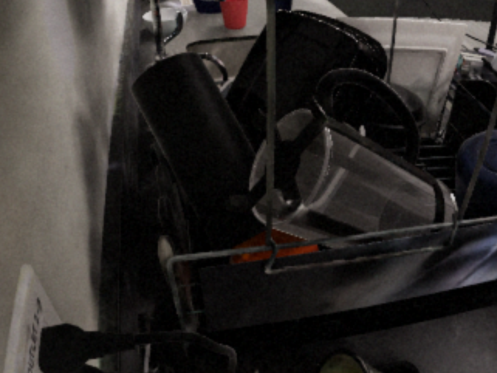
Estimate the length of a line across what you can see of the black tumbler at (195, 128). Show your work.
Actual size ≈ 17.6 cm
Opposite edges: (159, 60), (253, 236)
Size in pixels = √((253 - 159)² + (236 - 60)²) = 200 px
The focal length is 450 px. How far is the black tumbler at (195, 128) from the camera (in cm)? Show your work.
Distance = focal length · actual size / size in pixels = 450 · 17.6 / 200 = 39.6 cm
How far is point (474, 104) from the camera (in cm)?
49.8
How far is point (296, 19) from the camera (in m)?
0.429
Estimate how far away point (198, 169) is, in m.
0.384
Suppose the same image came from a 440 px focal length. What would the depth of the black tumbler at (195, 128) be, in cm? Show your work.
Distance = focal length · actual size / size in pixels = 440 · 17.6 / 200 = 38.7 cm
